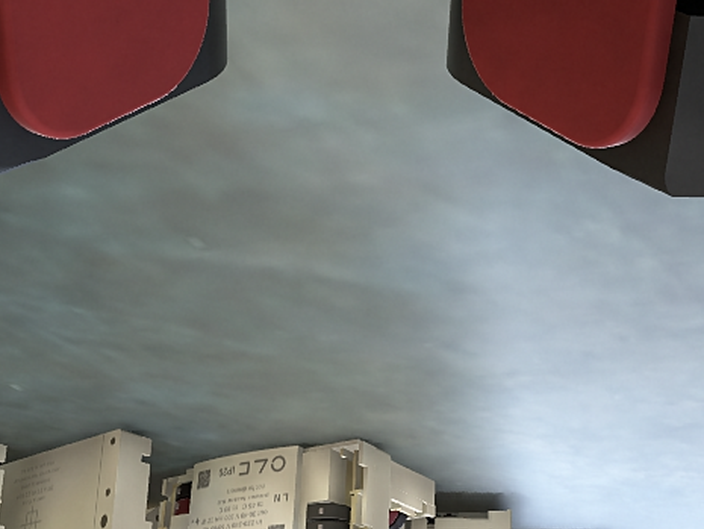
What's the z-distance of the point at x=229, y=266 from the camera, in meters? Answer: 0.315
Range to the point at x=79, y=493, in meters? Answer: 0.430
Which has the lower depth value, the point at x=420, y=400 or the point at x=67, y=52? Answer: point at x=67, y=52
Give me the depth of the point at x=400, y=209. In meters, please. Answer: 0.287
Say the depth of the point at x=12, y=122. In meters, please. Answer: 0.125
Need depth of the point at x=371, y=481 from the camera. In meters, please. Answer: 0.425
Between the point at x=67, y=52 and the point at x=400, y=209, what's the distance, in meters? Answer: 0.166
